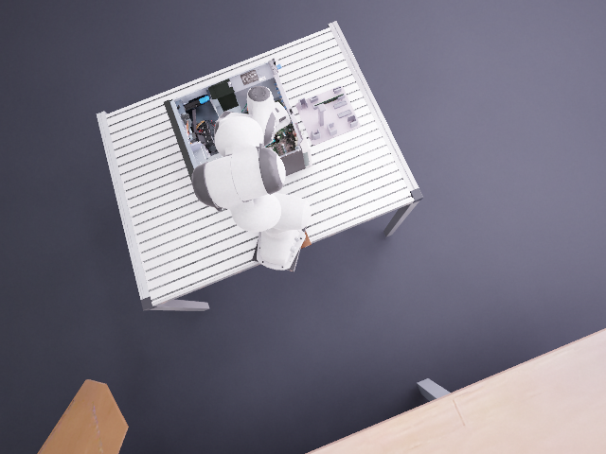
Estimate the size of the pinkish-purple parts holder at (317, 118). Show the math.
Physical span ≈ 22.1 cm
Opposite edges: (304, 124), (351, 104)
Span in the image = √((351 - 304)² + (124 - 104)²) = 51 px
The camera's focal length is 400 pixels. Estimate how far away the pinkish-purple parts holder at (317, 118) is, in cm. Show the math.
Distance = focal length × physical span / span in the image = 400 × 22.1 / 51 = 173.3 cm
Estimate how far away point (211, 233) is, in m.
1.624
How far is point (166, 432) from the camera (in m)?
2.208
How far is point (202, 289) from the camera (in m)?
2.368
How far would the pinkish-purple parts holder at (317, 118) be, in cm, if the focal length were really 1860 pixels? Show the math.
Distance = focal length × physical span / span in the image = 1860 × 22.1 / 51 = 806.0 cm
